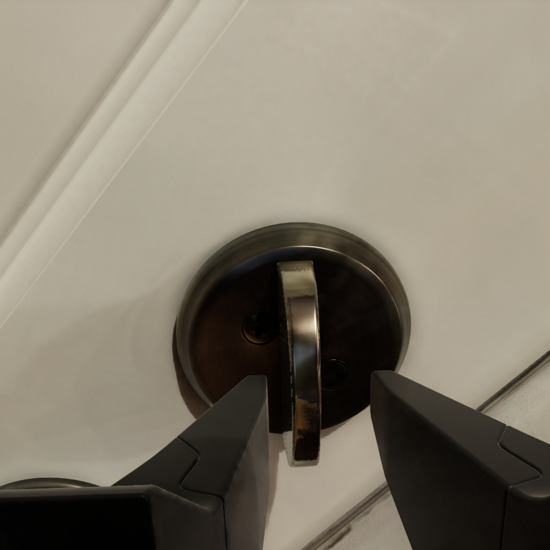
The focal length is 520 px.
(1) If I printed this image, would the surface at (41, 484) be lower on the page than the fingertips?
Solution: Yes
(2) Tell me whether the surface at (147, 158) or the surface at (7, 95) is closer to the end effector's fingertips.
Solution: The surface at (147, 158)
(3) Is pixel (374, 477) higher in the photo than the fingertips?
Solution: No
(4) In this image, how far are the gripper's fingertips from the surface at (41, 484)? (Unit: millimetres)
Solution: 98 mm
